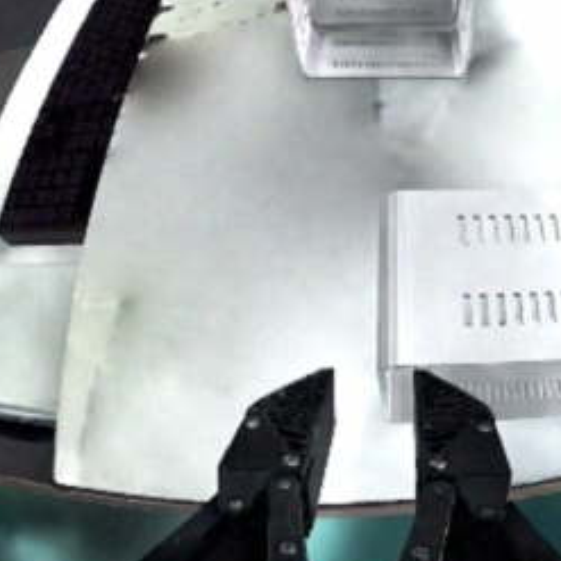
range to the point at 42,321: 38.7 centimetres.
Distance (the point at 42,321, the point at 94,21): 39.4 centimetres.
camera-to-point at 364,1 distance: 39.5 centimetres.
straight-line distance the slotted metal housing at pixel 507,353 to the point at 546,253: 3.4 centimetres.
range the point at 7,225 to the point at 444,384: 42.9 centimetres.
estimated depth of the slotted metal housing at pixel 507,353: 12.8 centimetres.
